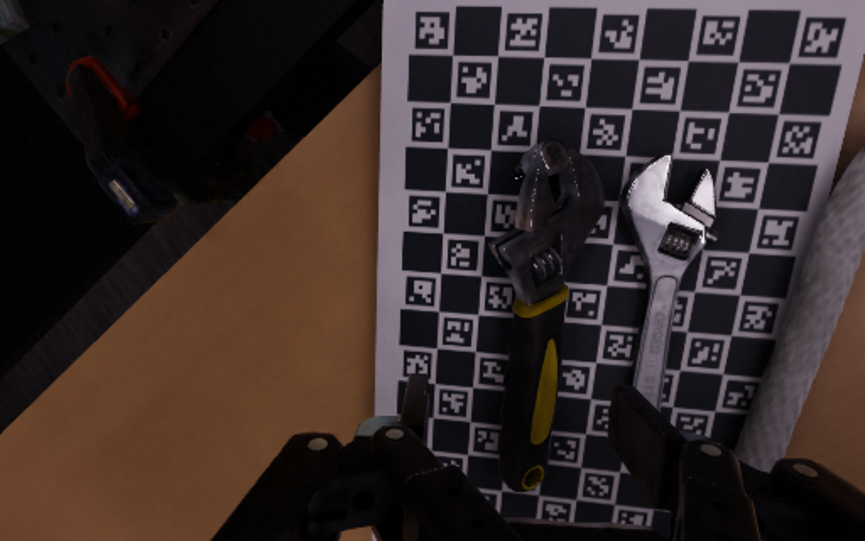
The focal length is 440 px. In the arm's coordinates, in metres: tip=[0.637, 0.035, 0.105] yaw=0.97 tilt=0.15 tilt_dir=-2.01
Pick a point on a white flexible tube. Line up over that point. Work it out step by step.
White flexible tube: pixel (842, 222)
Where the gripper would land: (514, 354)
Gap right in the picture ≈ 0.125 m
Gap up in the picture ≈ 0.067 m
Picture right, in the arm's axes = (cos(yaw), sin(yaw)) = (cos(0.97), sin(0.97)) = (0.565, 0.825)
Picture up, in the arm's axes = (-sin(yaw), cos(yaw)) = (-0.825, 0.565)
Move = gap right × picture right + gap up × picture up = 0.125 × (0.565, 0.825) + 0.067 × (-0.825, 0.565) = (0.015, 0.141) m
Goal = tip + move = (0.637, 0.035) + (0.015, 0.141) = (0.652, 0.176) m
Length of the move = √(0.015² + 0.141²) = 0.142 m
Lined up already (within 0.02 m)? 0.142 ≥ 0.02, so no
